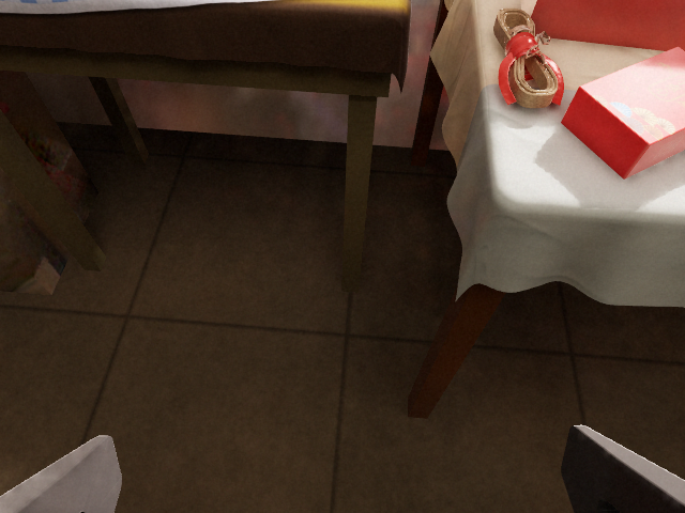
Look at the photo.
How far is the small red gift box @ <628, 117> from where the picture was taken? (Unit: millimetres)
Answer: Around 390 millimetres.
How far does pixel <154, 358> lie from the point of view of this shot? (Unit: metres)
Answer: Around 1.066 metres.
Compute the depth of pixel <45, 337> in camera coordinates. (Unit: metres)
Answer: Around 1.088 metres.
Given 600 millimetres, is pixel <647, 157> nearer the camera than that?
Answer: Yep.
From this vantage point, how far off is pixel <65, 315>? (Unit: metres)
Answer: Around 1.117 metres.
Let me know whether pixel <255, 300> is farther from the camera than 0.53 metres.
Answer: Yep.
